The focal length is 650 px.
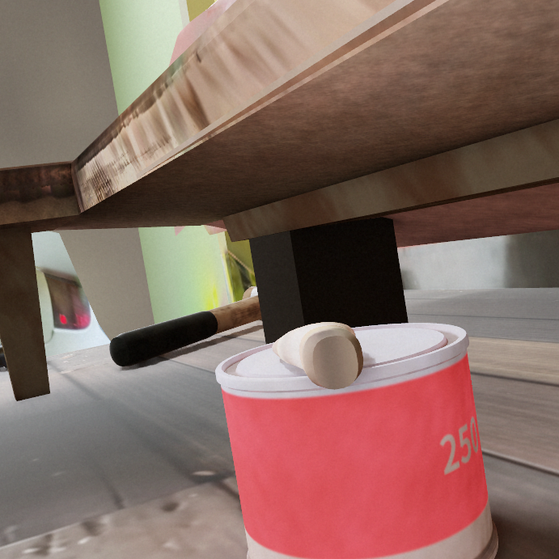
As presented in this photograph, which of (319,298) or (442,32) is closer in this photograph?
(442,32)

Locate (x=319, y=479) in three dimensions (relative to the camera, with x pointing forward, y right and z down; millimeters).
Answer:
(166, 10, 51)

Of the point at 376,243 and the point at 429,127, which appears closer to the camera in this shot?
the point at 429,127

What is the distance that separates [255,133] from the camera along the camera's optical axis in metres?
0.275

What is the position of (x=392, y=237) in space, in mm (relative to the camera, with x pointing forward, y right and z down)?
(556, 97, -36)

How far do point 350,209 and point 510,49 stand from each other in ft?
0.848

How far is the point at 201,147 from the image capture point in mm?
297

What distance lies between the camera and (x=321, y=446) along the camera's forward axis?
165 mm

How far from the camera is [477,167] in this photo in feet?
1.086

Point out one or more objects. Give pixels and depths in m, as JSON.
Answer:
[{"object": "hammer", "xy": [177, 332], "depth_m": 0.695}]

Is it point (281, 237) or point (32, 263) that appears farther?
point (32, 263)

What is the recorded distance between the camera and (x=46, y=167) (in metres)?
0.523

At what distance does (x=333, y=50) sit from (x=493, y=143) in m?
0.160

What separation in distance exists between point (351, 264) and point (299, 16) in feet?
1.126

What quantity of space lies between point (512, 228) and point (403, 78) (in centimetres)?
36.5

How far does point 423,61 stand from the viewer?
0.192 metres

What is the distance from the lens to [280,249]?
532 mm

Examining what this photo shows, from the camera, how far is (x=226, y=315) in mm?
763
